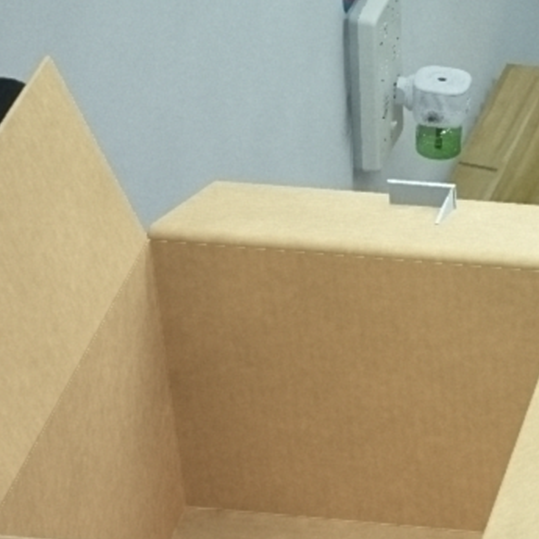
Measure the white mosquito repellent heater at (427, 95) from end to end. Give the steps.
True size ≈ 7.3 cm
Edges: (395, 94), (470, 98)
Apparent size = √((470 − 395)² + (98 − 94)²) = 75 px
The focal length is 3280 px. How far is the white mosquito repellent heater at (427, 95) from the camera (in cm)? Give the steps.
Distance from the camera = focal length × true size / apparent size = 3280 × 7.3 / 75 = 319.3 cm
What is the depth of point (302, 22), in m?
2.962
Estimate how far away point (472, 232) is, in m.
1.619
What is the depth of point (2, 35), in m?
2.259
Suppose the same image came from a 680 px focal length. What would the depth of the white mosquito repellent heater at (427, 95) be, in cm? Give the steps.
Distance from the camera = focal length × true size / apparent size = 680 × 7.3 / 75 = 66.2 cm
